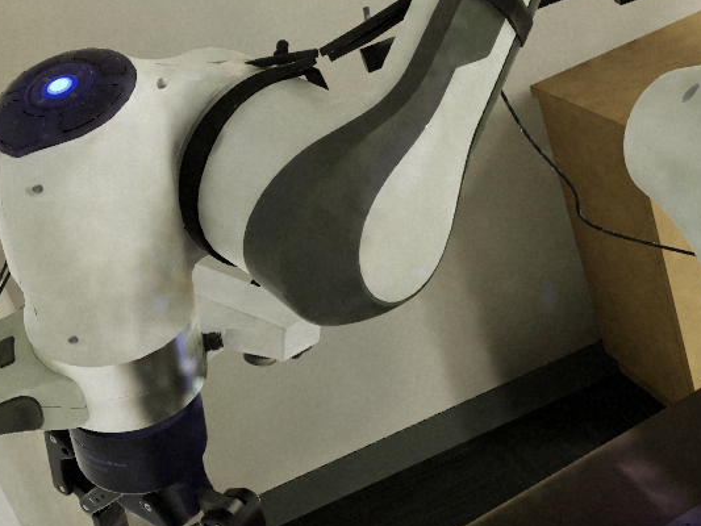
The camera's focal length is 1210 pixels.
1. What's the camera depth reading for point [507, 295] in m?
~2.59 meters
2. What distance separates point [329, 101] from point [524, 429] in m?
~2.17 meters
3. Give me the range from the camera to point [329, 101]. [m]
~0.56 meters
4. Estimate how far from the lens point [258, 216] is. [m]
~0.54 meters
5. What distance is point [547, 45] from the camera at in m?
~2.43 meters
